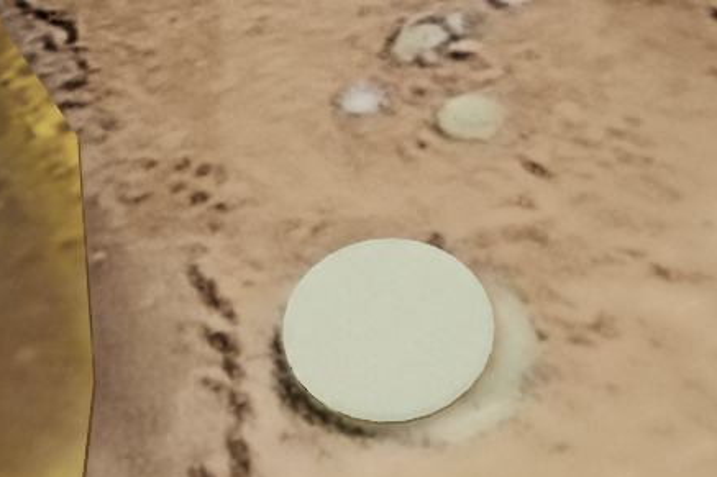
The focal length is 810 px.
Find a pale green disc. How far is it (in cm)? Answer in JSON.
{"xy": [360, 331], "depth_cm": 13.6}
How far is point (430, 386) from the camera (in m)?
0.128
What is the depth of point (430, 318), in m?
0.135
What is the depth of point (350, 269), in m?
0.143
